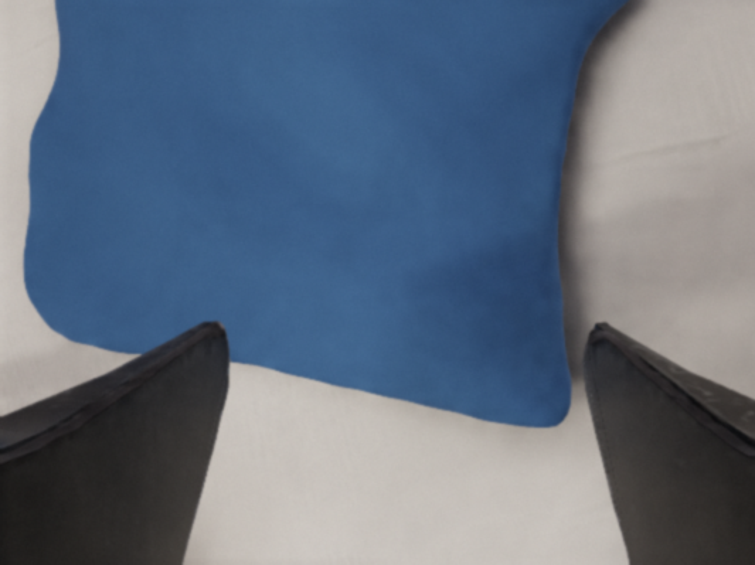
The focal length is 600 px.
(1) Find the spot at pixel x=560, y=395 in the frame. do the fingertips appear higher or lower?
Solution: higher
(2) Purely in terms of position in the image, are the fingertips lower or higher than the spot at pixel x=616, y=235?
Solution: lower
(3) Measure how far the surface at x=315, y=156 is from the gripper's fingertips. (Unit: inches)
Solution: 5.2
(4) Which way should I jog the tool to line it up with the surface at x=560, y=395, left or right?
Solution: right
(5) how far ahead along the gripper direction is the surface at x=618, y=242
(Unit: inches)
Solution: 3.4
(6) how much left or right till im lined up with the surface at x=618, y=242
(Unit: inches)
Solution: right 3.3
